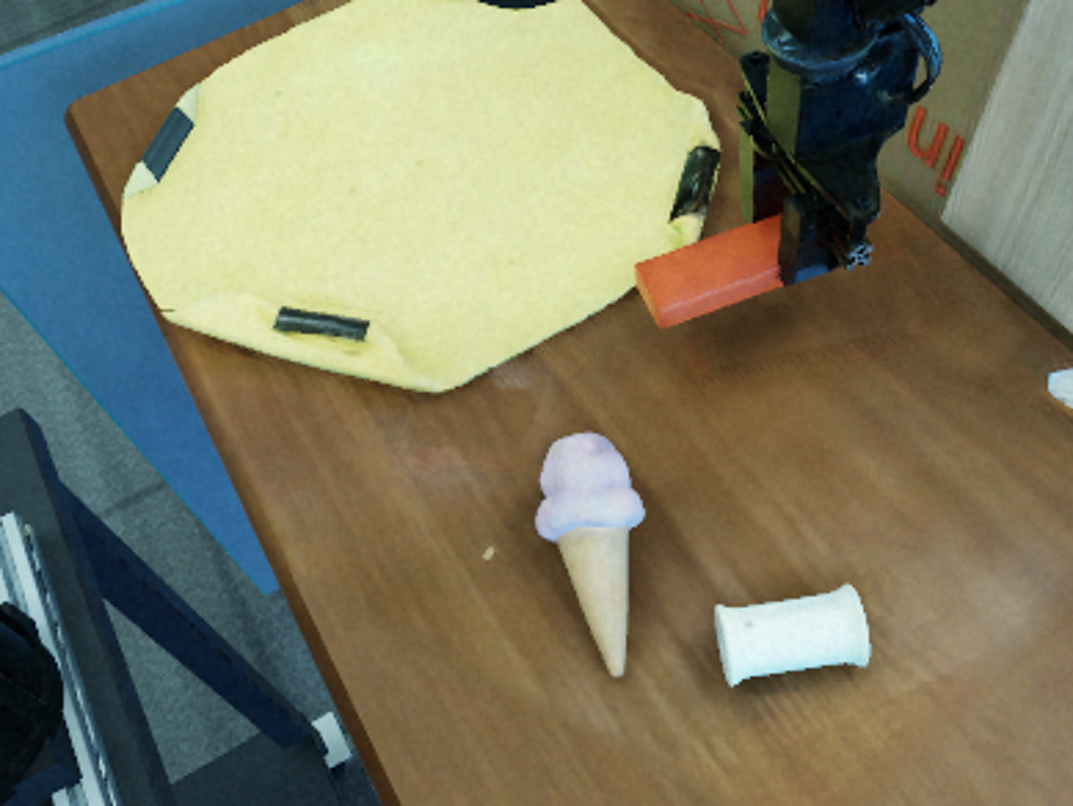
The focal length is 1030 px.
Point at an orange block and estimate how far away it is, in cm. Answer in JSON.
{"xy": [710, 269], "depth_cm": 43.6}
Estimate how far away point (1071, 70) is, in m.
0.388
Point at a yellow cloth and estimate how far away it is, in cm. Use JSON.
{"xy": [343, 219], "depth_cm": 53.3}
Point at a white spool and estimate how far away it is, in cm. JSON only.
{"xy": [781, 644], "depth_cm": 36.4}
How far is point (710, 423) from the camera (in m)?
0.445
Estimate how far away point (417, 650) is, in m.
0.406
